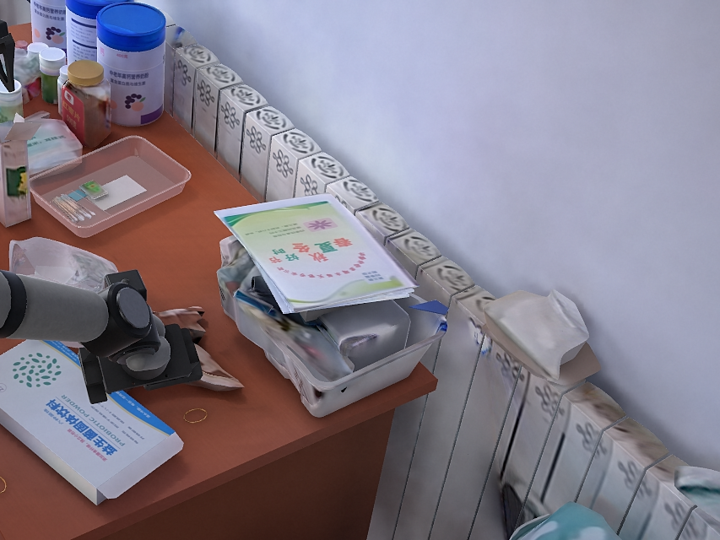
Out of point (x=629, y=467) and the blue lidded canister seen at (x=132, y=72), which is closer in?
point (x=629, y=467)
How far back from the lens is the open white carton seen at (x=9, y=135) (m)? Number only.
1.92
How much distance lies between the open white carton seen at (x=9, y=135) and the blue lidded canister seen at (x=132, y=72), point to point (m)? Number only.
0.36
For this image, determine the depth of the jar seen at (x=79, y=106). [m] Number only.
2.17
